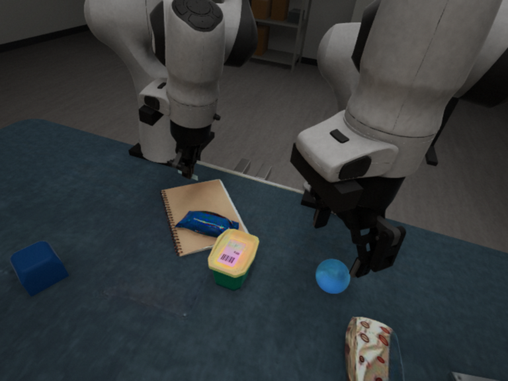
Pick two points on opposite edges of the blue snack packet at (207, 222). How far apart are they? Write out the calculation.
True size ≈ 5.4 cm
Opposite edges: (204, 235), (210, 211)
Size in the image = √((210 - 204)² + (235 - 211)²) = 25 px
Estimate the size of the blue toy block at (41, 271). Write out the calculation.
True size ≈ 7.9 cm
Opposite edges: (27, 246), (49, 286)
Size in the image = √((49 - 27)² + (286 - 246)²) = 46 px
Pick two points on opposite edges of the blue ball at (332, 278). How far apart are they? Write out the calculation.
True size ≈ 6.1 cm
Opposite edges: (332, 258), (332, 293)
Size in the image = 293 - 258 = 35 px
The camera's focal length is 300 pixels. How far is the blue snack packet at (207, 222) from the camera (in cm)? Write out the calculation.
Depth = focal length · true size / size in the image = 300 · 5.4 / 25 = 64.8 cm
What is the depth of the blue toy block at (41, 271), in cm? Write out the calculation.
Depth = focal length · true size / size in the image = 300 · 7.9 / 46 = 51.5 cm
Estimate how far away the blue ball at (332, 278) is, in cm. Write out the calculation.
Depth = focal length · true size / size in the image = 300 · 6.1 / 35 = 52.3 cm
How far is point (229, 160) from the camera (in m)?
2.16
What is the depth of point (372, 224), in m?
0.34
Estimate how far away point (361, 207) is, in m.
0.34
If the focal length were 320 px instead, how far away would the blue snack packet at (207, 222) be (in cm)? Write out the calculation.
Depth = focal length · true size / size in the image = 320 · 5.4 / 25 = 69.1 cm
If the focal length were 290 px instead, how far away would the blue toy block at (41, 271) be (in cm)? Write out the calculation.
Depth = focal length · true size / size in the image = 290 · 7.9 / 46 = 49.8 cm
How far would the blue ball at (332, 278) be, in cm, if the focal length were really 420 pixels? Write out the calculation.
Depth = focal length · true size / size in the image = 420 · 6.1 / 35 = 73.2 cm
